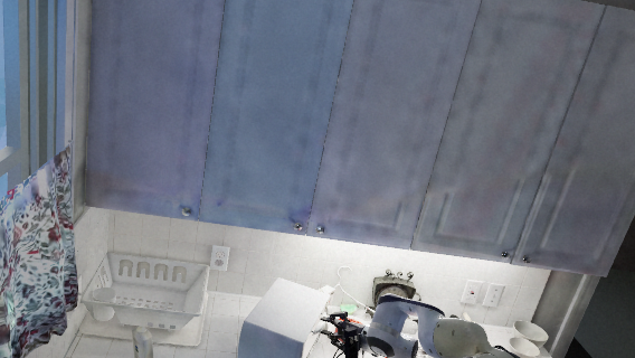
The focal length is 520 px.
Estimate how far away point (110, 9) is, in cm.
152.8
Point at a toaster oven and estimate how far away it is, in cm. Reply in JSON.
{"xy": [273, 330], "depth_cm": 174.6}
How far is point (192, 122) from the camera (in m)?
1.663
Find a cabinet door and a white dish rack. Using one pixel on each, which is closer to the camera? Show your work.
Cabinet door: pixel (294, 81), depth ≈ 162.9 cm
White dish rack: pixel (96, 302), depth ≈ 184.1 cm
Comparison: 162.9 < 184.1
Closer to the camera: cabinet door
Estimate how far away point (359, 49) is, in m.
1.602
